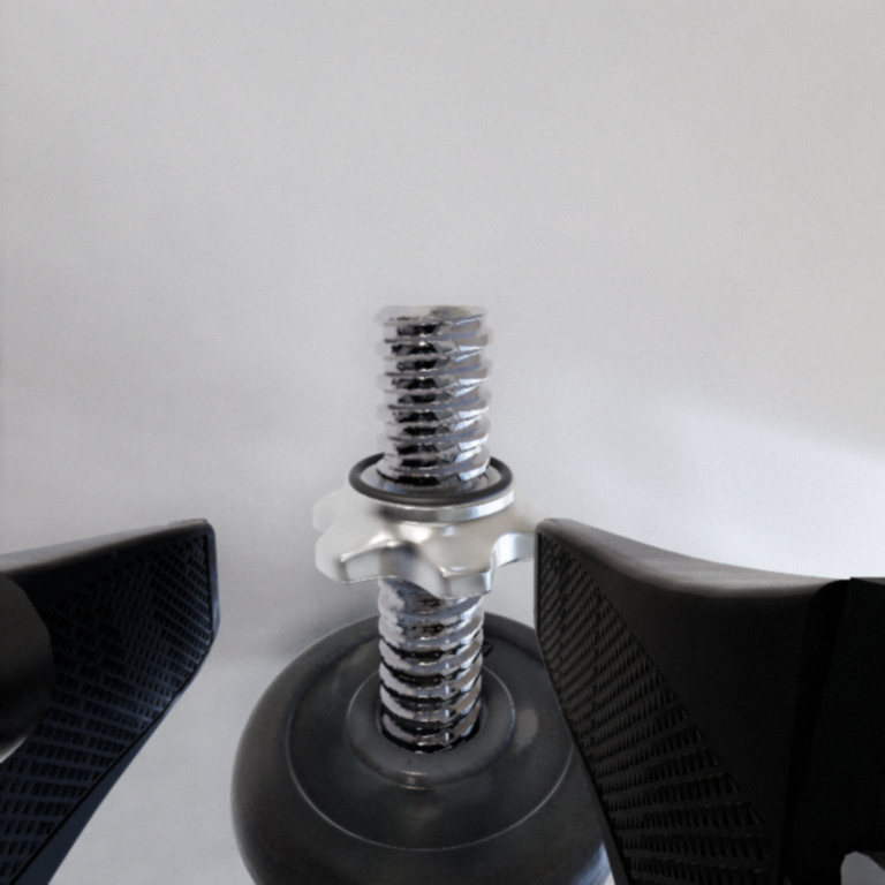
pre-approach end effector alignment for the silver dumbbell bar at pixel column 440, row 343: right by 1.1 cm; up by 4.1 cm
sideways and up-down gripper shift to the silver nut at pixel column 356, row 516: left by 0.5 cm; up by 0.8 cm
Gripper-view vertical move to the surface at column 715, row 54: up
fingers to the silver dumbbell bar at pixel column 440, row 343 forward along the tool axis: 0.6 cm
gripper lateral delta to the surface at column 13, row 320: left by 8.3 cm
